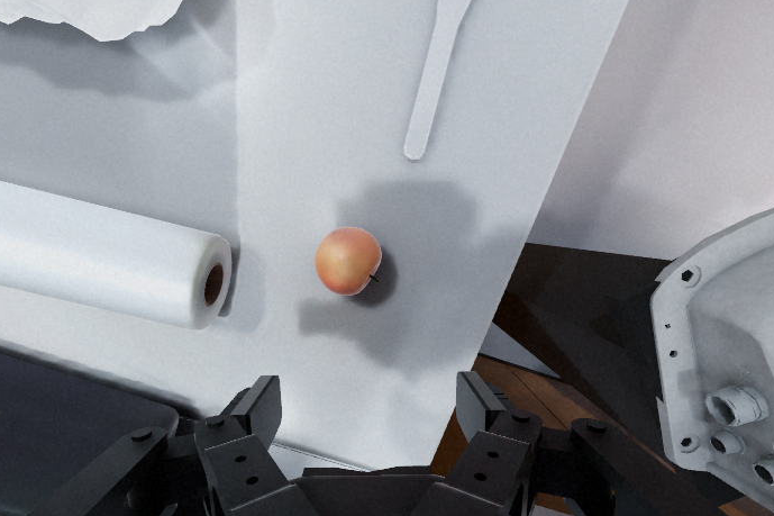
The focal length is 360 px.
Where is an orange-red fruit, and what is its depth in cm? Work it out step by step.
Location: (354, 259)
Endpoints: (348, 227), (348, 295)
Apparent size = 295 - 227 = 68 px
Physical size: about 4.5 cm
Distance from the camera = focal length * physical size / apparent size = 360 * 4.5 / 68 = 23.8 cm
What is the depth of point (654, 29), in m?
0.924
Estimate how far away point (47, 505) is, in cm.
7.5
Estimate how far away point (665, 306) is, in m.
0.255
